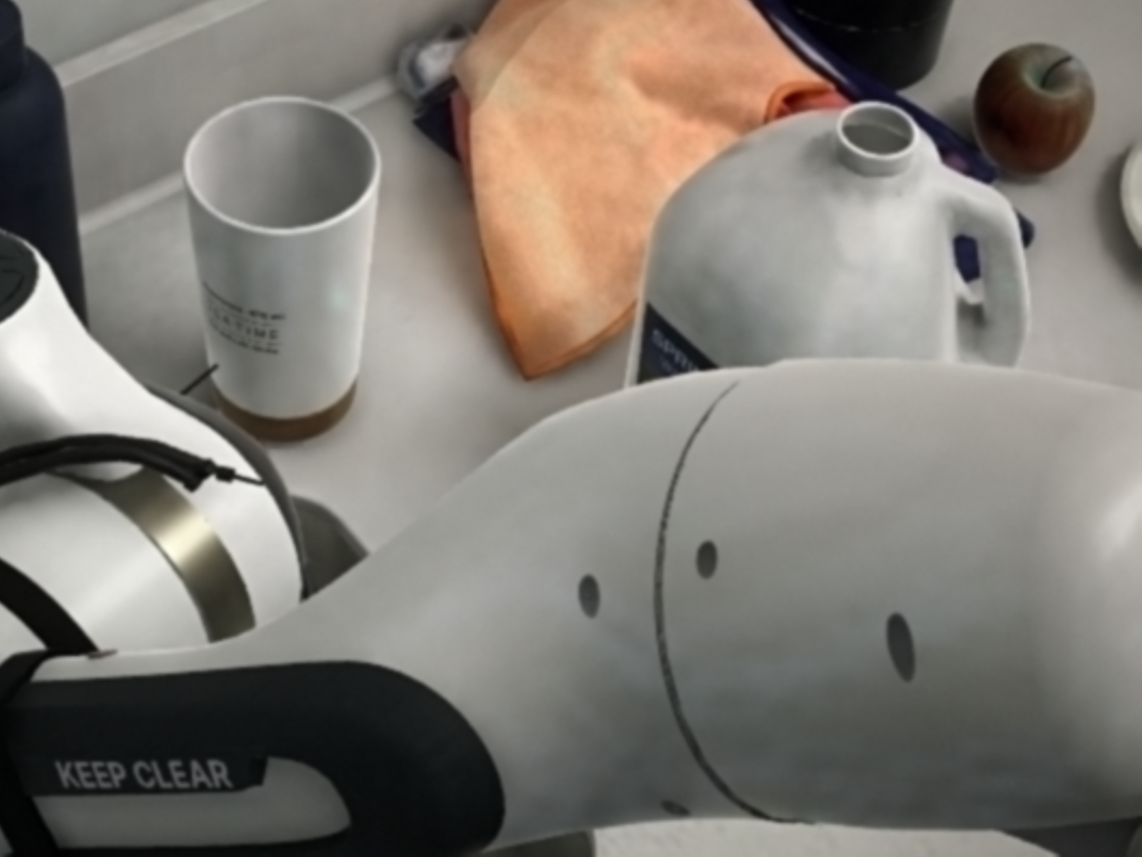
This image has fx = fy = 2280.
1. camera to the orange cloth at <678, 48> distance pls
Answer in meters.
1.195
2. What's the minimum gripper opening that fits around the white cup (meters)?
0.080
3. For a 0.1 m opening, is the apple narrow enough? Write 1 for yes and 0 for no.
1
4. Which is nearer in depth, the apple or the white cup?
white cup
5. The white cup at <281, 236> from the orange cloth at <678, 48>, distance (meters)?
0.300
6. The white cup length (meters)?
0.172
